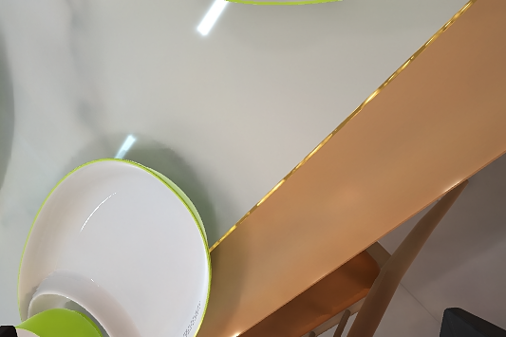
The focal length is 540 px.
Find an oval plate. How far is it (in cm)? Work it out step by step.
Pixel: (146, 239)
Endpoints: (39, 208), (199, 328)
Apparent span = sqrt((199 - 39)**2 + (328 - 208)**2) = 200 px
True span ~ 19.1 cm
Depth = focal length * true span / apparent span = 540 * 19.1 / 200 = 51.6 cm
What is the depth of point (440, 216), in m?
0.953
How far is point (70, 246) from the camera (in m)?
0.570
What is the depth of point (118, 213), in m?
0.506
